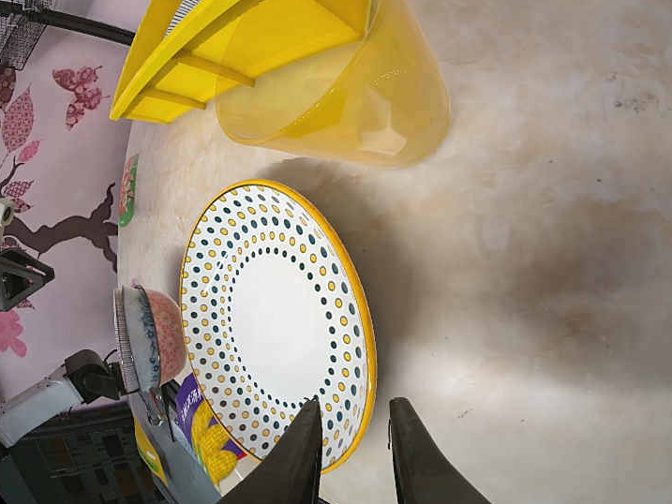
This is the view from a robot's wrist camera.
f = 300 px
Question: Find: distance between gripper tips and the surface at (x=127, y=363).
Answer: 24.5 cm.

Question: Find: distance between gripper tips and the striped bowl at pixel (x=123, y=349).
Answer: 24.2 cm.

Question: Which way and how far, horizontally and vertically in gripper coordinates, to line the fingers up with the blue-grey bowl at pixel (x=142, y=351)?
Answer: Left 19.3 cm, then down 8.5 cm.

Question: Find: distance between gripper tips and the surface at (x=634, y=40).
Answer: 21.3 cm.

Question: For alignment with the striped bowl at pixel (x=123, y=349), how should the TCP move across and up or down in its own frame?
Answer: Left 20.8 cm, then down 7.8 cm.

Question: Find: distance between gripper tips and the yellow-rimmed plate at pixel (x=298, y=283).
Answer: 11.0 cm.

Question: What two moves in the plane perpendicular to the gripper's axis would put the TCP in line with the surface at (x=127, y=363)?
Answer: Left 20.7 cm, then down 9.2 cm.

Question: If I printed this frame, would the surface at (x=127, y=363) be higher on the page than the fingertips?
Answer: Yes.

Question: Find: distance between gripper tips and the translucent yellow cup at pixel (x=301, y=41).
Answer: 16.3 cm.

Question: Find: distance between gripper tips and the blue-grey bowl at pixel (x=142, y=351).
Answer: 23.6 cm.

